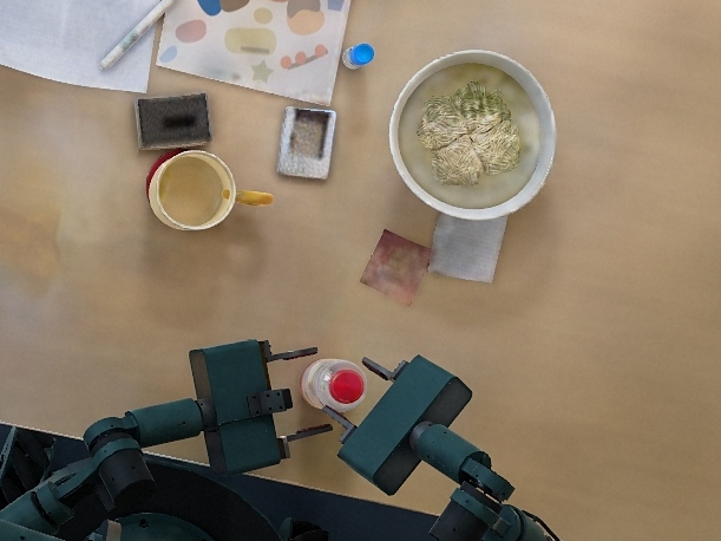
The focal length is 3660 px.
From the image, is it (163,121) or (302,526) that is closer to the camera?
(163,121)

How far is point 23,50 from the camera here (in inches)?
175.06

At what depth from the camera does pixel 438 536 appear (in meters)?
4.08

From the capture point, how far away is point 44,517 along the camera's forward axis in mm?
4268

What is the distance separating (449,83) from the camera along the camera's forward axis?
445.8 centimetres

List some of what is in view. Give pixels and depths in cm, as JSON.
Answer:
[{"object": "white paper sheet", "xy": [54, 38], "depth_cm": 445.3}, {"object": "cream mug", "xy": [188, 197], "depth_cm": 447.2}, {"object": "dark rectangular block", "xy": [168, 128], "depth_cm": 445.8}, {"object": "noodles", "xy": [457, 167], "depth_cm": 445.5}, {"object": "white bowl", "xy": [538, 157], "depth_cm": 447.6}]

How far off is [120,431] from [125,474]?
69 millimetres

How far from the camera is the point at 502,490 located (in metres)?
4.08

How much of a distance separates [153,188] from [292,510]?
0.96 m

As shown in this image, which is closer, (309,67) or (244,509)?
(309,67)

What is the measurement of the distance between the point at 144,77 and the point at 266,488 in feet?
3.14

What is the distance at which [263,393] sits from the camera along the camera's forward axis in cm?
434.7

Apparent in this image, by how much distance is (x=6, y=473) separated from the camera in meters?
5.08

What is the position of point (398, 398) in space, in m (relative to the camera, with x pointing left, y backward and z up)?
(-0.044, -4.230, -0.148)

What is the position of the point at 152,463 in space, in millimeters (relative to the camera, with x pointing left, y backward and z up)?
(281, -4955, -261)

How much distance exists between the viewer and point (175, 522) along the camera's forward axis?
4.95 meters

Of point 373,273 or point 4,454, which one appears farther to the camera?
point 4,454

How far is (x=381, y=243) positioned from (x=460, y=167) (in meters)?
0.15
